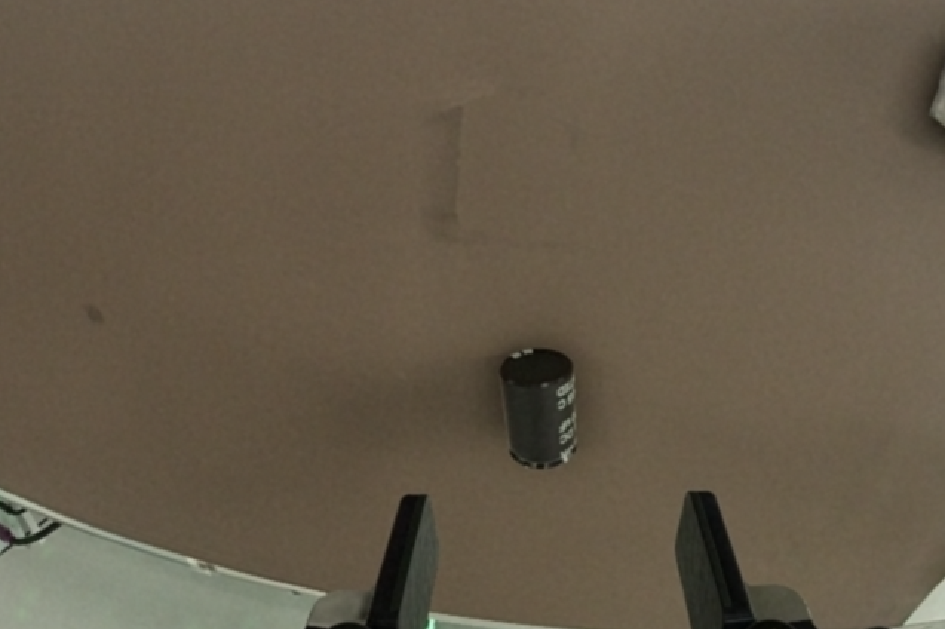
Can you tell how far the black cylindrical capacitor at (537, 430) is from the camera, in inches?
Roughly 8.6 inches.
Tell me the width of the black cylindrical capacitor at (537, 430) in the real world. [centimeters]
Roughly 2.9 centimeters.
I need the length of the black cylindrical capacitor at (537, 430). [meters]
Roughly 0.052 meters.
